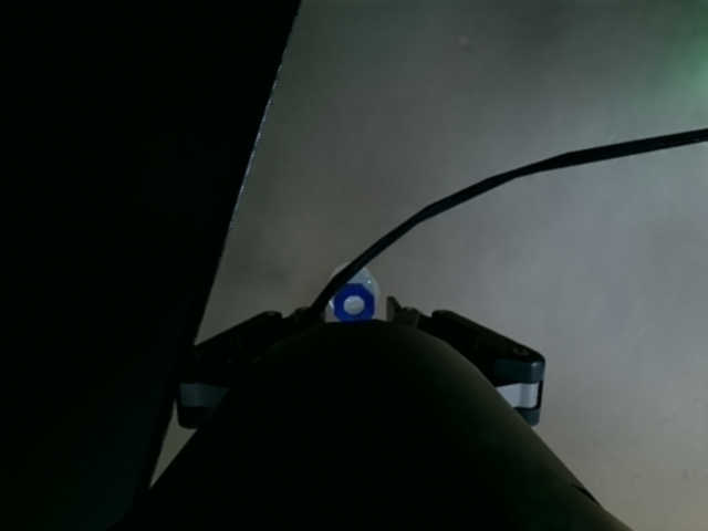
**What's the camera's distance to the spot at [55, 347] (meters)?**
0.169 meters, roughly.

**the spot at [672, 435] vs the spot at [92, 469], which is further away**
The spot at [672, 435], by depth.

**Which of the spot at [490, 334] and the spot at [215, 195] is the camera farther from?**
The spot at [215, 195], by depth.

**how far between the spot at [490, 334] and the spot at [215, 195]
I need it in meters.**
roughly 0.329 meters

